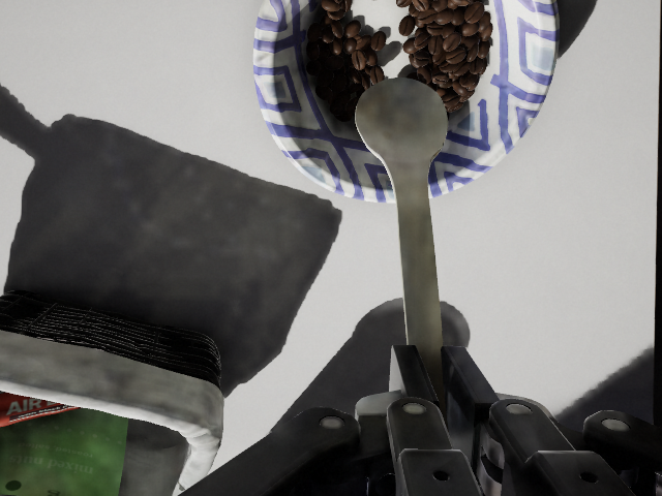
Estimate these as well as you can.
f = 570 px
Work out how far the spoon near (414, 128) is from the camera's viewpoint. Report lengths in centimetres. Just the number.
22.9
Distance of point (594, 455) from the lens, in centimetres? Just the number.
9.9
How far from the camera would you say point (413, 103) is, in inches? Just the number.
9.2
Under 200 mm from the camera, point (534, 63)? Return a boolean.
false
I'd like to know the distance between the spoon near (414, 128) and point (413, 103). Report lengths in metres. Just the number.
0.012
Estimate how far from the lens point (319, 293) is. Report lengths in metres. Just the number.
0.406
